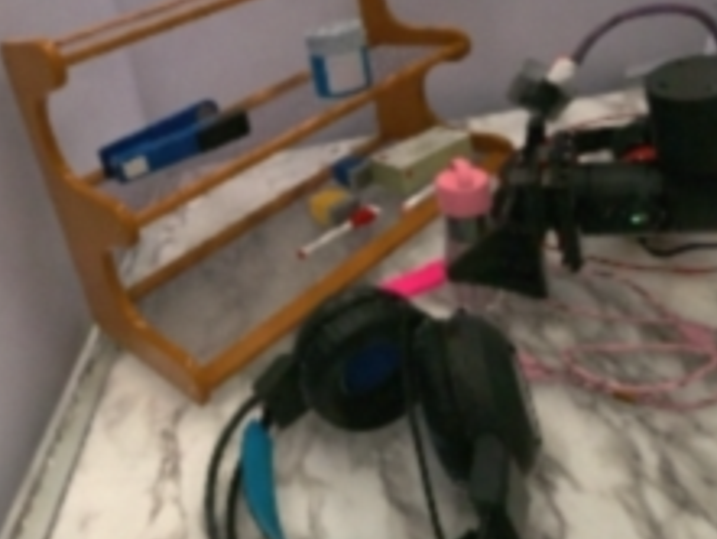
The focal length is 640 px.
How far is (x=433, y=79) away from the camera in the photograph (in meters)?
0.99

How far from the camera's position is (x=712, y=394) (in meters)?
0.52

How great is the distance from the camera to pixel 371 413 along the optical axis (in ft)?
1.64

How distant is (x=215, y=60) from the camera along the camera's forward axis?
929 mm

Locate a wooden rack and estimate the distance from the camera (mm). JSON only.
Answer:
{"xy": [251, 306], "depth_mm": 624}

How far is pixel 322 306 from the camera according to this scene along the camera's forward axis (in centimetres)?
47.2

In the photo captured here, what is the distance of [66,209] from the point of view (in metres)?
0.55

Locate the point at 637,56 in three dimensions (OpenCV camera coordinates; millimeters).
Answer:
(394, -324, 1022)

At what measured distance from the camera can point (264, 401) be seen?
1.551ft

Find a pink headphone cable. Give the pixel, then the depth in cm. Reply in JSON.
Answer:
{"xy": [692, 339], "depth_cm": 55.5}

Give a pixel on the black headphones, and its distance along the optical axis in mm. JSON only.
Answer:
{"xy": [322, 378], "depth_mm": 461}

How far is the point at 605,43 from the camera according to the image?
1003 mm
